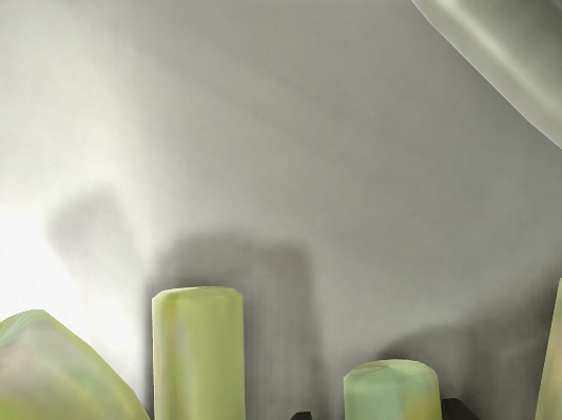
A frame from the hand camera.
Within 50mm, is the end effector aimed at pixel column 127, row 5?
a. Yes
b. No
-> b. No
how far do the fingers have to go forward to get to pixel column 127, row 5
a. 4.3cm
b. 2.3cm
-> a. 4.3cm
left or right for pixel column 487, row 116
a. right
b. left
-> a. right
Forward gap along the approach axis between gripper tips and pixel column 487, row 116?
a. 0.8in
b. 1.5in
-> a. 0.8in
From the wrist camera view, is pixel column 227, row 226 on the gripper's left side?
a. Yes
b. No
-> a. Yes
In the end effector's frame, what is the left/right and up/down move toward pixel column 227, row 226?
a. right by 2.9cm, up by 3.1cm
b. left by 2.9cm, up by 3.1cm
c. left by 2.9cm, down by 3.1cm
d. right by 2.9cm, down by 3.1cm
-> b. left by 2.9cm, up by 3.1cm
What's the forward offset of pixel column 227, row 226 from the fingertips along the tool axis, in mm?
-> 24mm.
